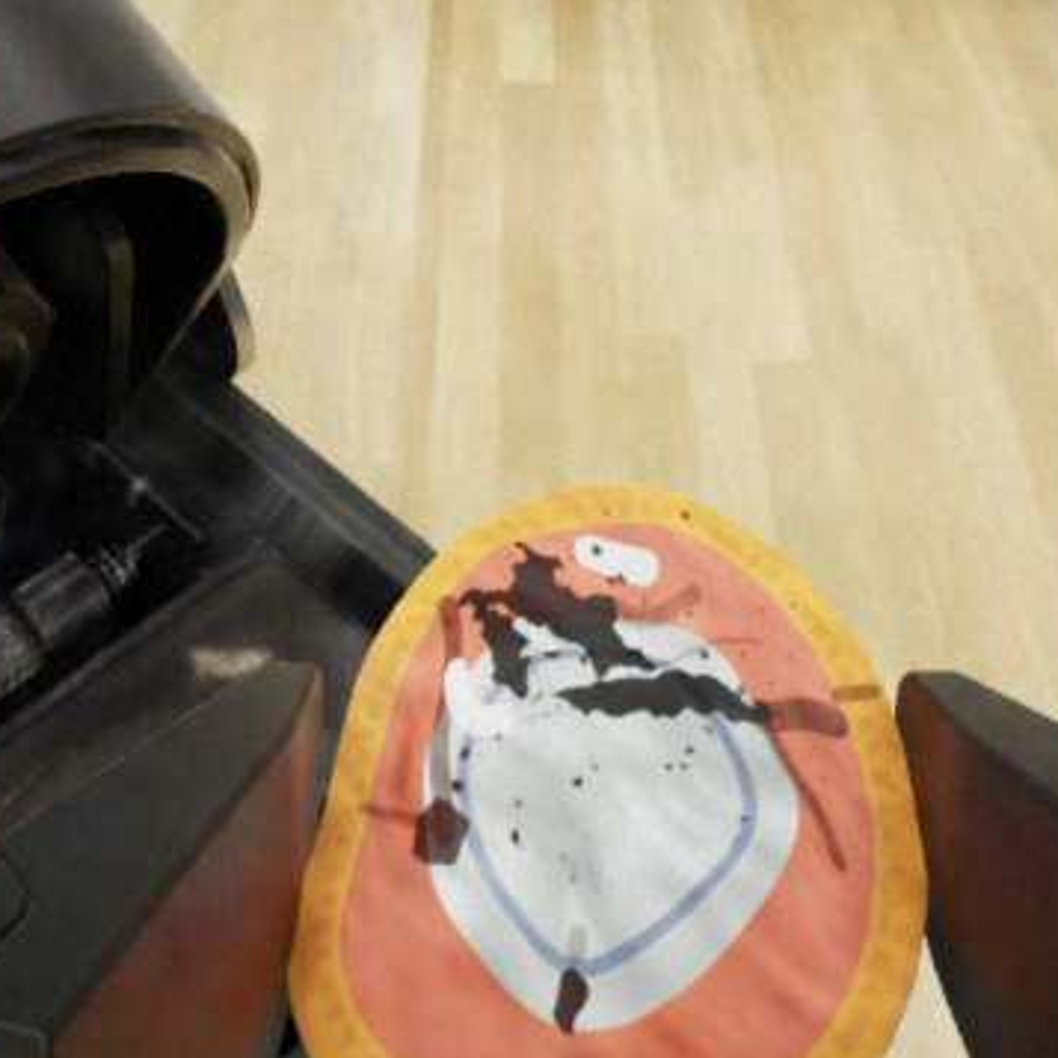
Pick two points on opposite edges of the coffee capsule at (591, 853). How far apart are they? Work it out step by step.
True size ≈ 4.2 cm
Edge pixels: (329, 786), (922, 939)
Size in pixels = √((922 − 329)² + (939 − 786)²) = 612 px
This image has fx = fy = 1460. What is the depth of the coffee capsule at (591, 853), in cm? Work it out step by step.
Distance = focal length × true size / size in pixels = 1460 × 4.2 / 612 = 10.0 cm
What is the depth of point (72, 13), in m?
0.14
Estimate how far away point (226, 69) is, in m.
0.75
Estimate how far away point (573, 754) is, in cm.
10.5
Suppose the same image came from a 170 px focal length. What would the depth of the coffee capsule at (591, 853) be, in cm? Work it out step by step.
Distance = focal length × true size / size in pixels = 170 × 4.2 / 612 = 1.2 cm
